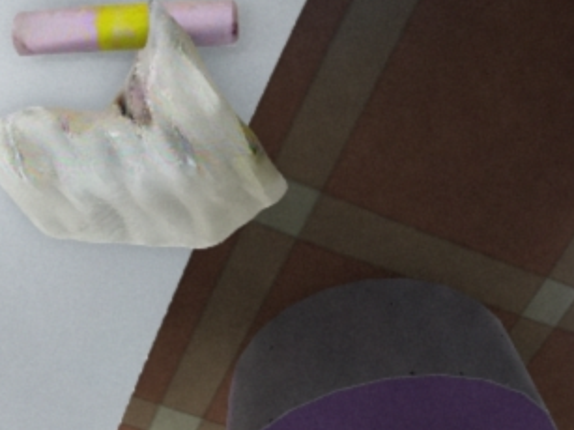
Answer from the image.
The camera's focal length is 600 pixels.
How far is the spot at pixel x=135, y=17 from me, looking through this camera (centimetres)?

about 35.7 centimetres

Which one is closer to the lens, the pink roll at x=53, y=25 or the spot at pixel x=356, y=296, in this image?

the pink roll at x=53, y=25

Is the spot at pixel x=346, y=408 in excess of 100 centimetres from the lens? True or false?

false

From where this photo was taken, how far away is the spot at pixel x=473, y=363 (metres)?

about 0.812 metres

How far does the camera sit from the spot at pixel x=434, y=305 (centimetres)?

about 93.8 centimetres

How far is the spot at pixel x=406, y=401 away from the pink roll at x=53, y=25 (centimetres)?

about 66.0 centimetres

